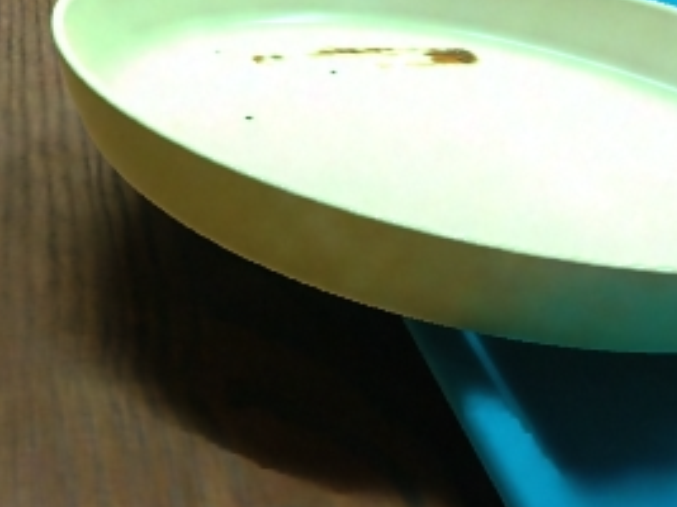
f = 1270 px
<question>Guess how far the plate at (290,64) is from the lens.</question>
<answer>12.2 inches</answer>
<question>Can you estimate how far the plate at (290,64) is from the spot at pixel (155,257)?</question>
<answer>2.6 inches</answer>
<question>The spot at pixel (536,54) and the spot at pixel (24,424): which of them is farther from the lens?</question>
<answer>the spot at pixel (536,54)</answer>
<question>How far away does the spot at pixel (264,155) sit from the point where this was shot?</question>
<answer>10.1 inches</answer>
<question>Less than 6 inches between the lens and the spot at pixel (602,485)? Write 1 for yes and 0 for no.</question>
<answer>0</answer>
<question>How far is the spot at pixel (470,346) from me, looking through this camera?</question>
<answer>8.3 inches</answer>
